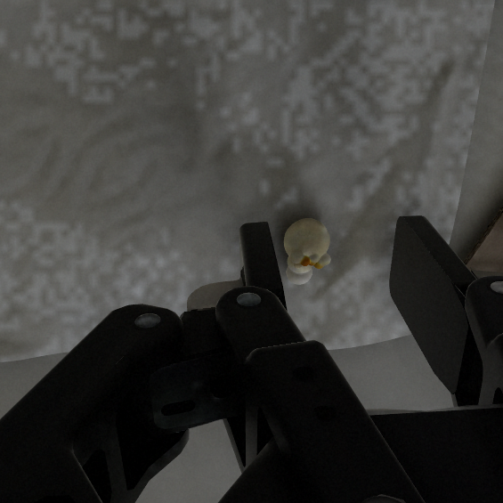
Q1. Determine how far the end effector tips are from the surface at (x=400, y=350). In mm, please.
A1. about 53mm

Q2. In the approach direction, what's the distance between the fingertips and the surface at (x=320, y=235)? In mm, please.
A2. about 7mm

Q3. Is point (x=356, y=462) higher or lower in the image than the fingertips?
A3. lower

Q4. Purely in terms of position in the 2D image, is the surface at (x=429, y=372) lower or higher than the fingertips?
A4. lower

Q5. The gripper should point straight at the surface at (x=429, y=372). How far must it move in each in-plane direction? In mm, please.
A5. 39mm to the right and 50mm down

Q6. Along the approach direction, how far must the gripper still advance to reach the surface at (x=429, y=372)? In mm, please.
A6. about 17mm

